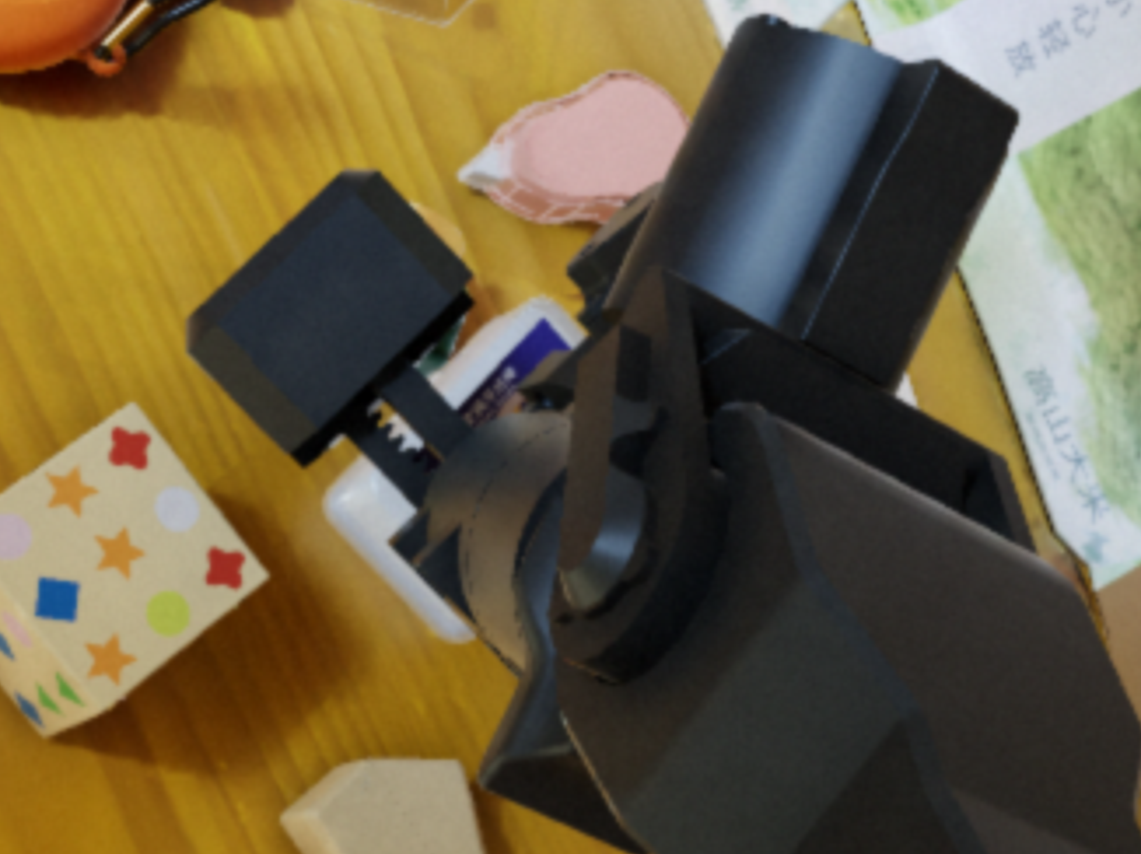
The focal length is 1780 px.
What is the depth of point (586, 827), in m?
0.313
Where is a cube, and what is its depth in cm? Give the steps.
Location: (113, 523)
Edges: (18, 479), (162, 664)
Apparent size = √((162 - 18)² + (664 - 479)²) = 234 px
Actual size ≈ 5.6 cm
Depth = focal length × actual size / apparent size = 1780 × 5.6 / 234 = 42.6 cm
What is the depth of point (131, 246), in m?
0.511
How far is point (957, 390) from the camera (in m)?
0.644
